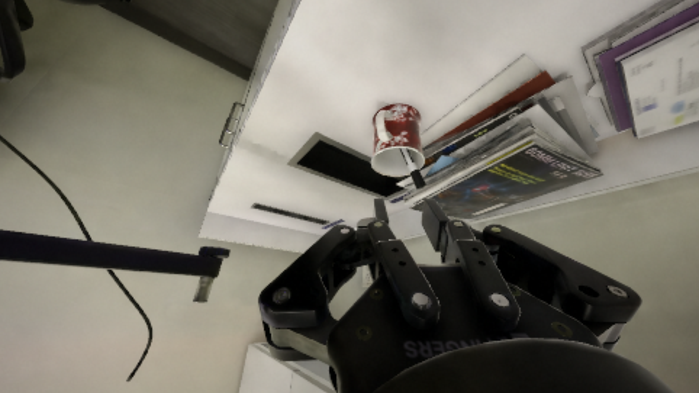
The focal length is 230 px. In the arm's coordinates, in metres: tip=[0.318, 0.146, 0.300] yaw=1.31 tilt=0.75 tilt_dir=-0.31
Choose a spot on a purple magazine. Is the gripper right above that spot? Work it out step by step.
Purple magazine: pixel (657, 29)
Going straight down, the gripper lands at: (395, 14)
Error right in the image ≈ 0.289 m
Error up in the image ≈ 0.010 m (as if seen from straight overhead; perspective puts the point's pixel below the landing spot)
Image right, in the arm's axes = (cos(yaw), sin(yaw)) = (cos(1.31), sin(1.31)) = (0.258, 0.966)
Image up, in the arm's axes = (-sin(yaw), cos(yaw)) = (-0.966, 0.258)
Move = error right × image right + error up × image up = 0.289 × (0.258, 0.966) + 0.010 × (-0.966, 0.258) = (0.065, 0.282) m
Target = tip + move = (0.318, 0.146) + (0.065, 0.282) = (0.383, 0.428) m
Length of the move = √(0.065² + 0.282²) = 0.289 m
Lined up (within 0.02 m)? 0.289 ≥ 0.02, so no
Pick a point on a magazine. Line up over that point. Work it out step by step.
Magazine: pixel (454, 145)
Going straight down, the gripper lands at: (395, 14)
Error right in the image ≈ 0.137 m
Error up in the image ≈ -0.192 m
Image right, in the arm's axes = (cos(yaw), sin(yaw)) = (cos(1.31), sin(1.31)) = (0.258, 0.966)
Image up, in the arm's axes = (-sin(yaw), cos(yaw)) = (-0.966, 0.258)
Move = error right × image right + error up × image up = 0.137 × (0.258, 0.966) + (-0.192) × (-0.966, 0.258) = (0.221, 0.083) m
Target = tip + move = (0.318, 0.146) + (0.221, 0.083) = (0.539, 0.229) m
Length of the move = √(0.221² + 0.083²) = 0.236 m
Lined up to begin with (within 0.02 m)? 0.236 ≥ 0.02, so no
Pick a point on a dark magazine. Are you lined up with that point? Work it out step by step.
Dark magazine: pixel (531, 167)
Going straight down, the gripper lands at: (395, 14)
Error right in the image ≈ 0.235 m
Error up in the image ≈ -0.151 m
Image right, in the arm's axes = (cos(yaw), sin(yaw)) = (cos(1.31), sin(1.31)) = (0.258, 0.966)
Image up, in the arm's axes = (-sin(yaw), cos(yaw)) = (-0.966, 0.258)
Move = error right × image right + error up × image up = 0.235 × (0.258, 0.966) + (-0.151) × (-0.966, 0.258) = (0.206, 0.188) m
Target = tip + move = (0.318, 0.146) + (0.206, 0.188) = (0.524, 0.334) m
Length of the move = √(0.206² + 0.188²) = 0.279 m
Lined up (within 0.02 m)? 0.279 ≥ 0.02, so no
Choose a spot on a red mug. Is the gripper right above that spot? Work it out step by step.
Red mug: pixel (400, 122)
Going straight down, the gripper lands at: (395, 14)
Error right in the image ≈ 0.027 m
Error up in the image ≈ -0.138 m
Image right, in the arm's axes = (cos(yaw), sin(yaw)) = (cos(1.31), sin(1.31)) = (0.258, 0.966)
Image up, in the arm's axes = (-sin(yaw), cos(yaw)) = (-0.966, 0.258)
Move = error right × image right + error up × image up = 0.027 × (0.258, 0.966) + (-0.138) × (-0.966, 0.258) = (0.140, -0.010) m
Target = tip + move = (0.318, 0.146) + (0.140, -0.010) = (0.458, 0.136) m
Length of the move = √(0.140² + (-0.010)²) = 0.140 m
Lined up (within 0.02 m)? 0.140 ≥ 0.02, so no
